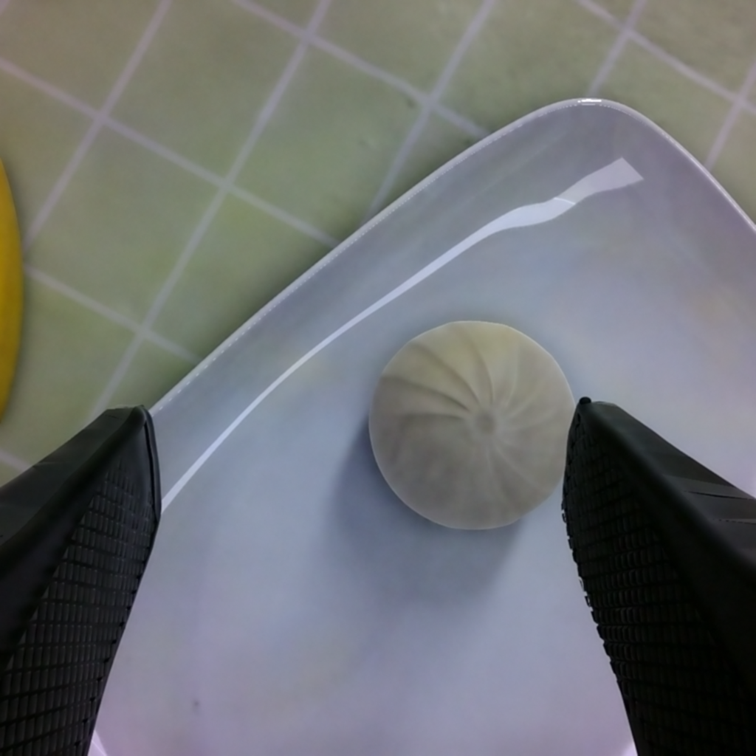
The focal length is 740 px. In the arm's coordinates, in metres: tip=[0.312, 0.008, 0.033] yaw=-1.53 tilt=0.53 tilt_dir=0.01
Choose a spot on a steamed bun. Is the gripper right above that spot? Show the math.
Steamed bun: pixel (491, 458)
Spot straight below the gripper: (348, 432)
Error right in the picture ~ 0.031 m
Error up in the picture ~ -0.004 m
Picture right, in the arm's axes = (cos(yaw), sin(yaw)) = (cos(-1.53), sin(-1.53)) = (0.041, -0.999)
Picture up, in the arm's axes = (-sin(yaw), cos(yaw)) = (0.999, 0.041)
Move = error right * picture right + error up * picture up = 0.031 * (0.041, -0.999) + (-0.004) * (0.999, 0.041) = (-0.003, -0.031) m
Target = tip + move = (0.312, 0.008) + (-0.003, -0.031) = (0.309, -0.023) m
Distance to move = sqrt((-0.003)**2 + (-0.031)**2) = 0.031 m
Lined up (within 0.02 m)? 0.031 >= 0.02, so no
